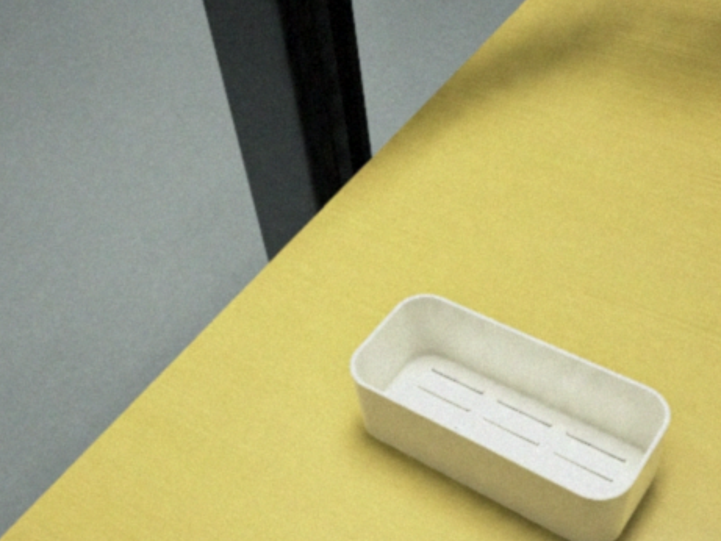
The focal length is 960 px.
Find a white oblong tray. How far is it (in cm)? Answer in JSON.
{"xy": [459, 363], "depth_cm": 54.7}
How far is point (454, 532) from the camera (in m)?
0.48
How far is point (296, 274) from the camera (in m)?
0.62
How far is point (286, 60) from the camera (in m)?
0.92
